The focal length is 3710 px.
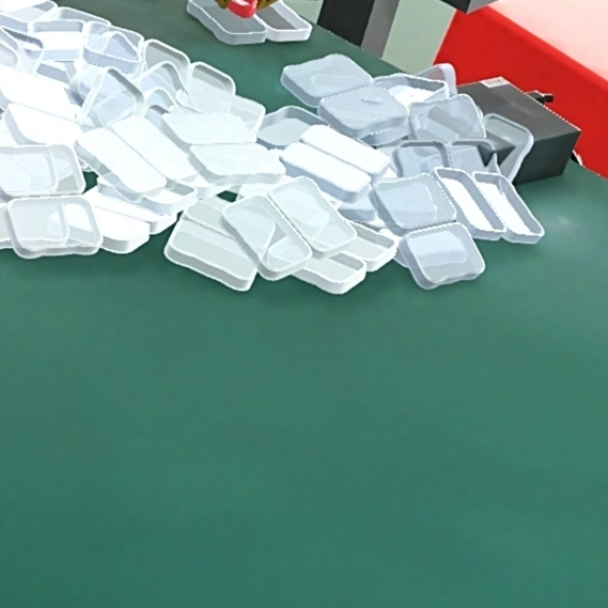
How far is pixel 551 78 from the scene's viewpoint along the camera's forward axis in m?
3.500

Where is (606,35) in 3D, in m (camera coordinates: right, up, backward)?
(0.290, 0.257, -3.558)

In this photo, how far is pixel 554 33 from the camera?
3528 millimetres

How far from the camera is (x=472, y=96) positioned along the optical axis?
8.353ft

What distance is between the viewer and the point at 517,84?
3.527 m

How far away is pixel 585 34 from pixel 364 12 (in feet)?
2.514

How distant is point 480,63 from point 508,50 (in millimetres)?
36

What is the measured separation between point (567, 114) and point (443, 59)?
0.155 meters

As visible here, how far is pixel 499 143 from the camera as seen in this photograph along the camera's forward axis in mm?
2494

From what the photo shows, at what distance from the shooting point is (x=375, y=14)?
2.819 metres

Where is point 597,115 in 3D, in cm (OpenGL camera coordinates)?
(27.5, 17.6, -347.1)

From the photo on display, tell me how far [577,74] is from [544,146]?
96.6cm

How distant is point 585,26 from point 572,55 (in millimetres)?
78

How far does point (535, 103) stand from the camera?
8.418 feet

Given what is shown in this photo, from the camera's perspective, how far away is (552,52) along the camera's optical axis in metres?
3.496

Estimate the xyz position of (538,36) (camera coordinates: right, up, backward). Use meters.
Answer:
(0.222, 0.253, -3.512)

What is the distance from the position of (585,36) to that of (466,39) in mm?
114

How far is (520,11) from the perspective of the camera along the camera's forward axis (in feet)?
11.660
